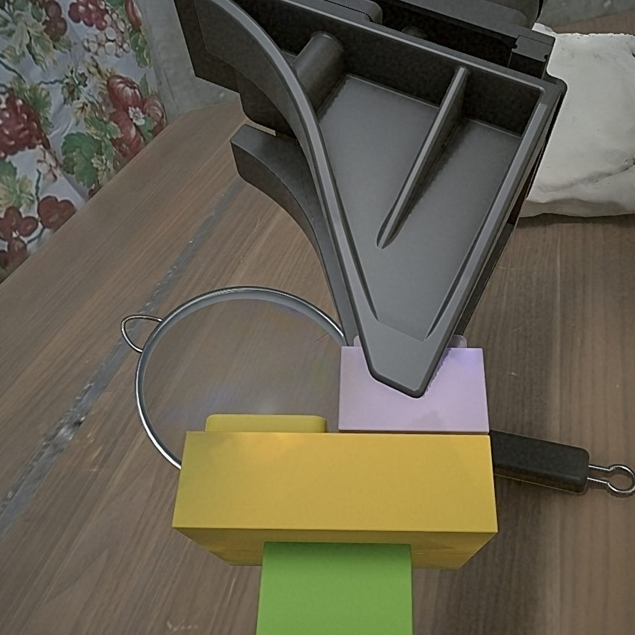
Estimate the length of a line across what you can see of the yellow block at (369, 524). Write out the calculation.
Actual span ≈ 6.4 cm
Opposite edges: (172, 524), (497, 524)
Apparent span = 497 - 172 = 325 px
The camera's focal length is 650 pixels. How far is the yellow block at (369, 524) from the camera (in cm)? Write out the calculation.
Depth = focal length * actual span / apparent span = 650 * 6.4 / 325 = 12.8 cm
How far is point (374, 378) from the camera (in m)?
0.142
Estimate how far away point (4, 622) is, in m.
0.365
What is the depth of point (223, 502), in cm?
12.9
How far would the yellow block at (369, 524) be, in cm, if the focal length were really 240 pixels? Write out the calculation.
Depth = focal length * actual span / apparent span = 240 * 6.4 / 325 = 4.7 cm
